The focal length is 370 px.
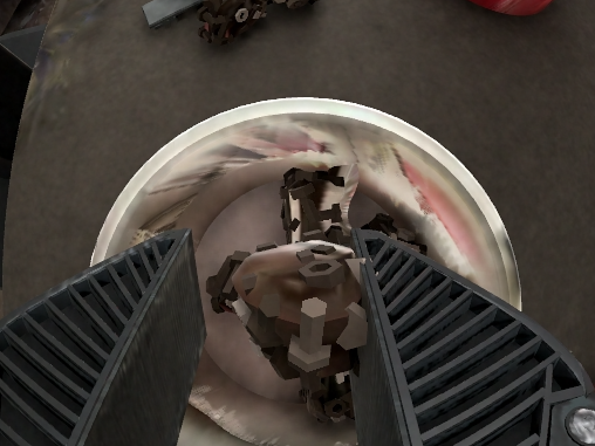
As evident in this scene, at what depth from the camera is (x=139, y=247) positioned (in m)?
0.06

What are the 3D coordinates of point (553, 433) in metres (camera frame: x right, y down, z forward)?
(0.025, 0.021, 0.027)

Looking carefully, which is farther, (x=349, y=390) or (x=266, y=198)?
(x=266, y=198)

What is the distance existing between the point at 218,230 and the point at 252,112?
70 millimetres

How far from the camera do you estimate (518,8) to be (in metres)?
0.15

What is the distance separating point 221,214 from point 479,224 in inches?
3.71

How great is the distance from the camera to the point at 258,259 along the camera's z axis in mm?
68

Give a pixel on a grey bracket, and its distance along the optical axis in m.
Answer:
(178, 4), 0.157 m

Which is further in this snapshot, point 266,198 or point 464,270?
point 266,198

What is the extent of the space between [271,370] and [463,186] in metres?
0.10

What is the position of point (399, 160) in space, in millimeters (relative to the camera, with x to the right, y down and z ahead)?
(25, -15, 89)

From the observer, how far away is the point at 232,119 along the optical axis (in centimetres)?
8.0

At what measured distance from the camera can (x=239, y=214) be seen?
14.1 cm

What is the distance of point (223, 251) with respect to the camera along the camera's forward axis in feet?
0.46

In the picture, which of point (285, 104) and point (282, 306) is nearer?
point (282, 306)

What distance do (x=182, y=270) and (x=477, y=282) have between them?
7.3 cm

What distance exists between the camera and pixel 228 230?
0.14m

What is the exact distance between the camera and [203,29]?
153mm
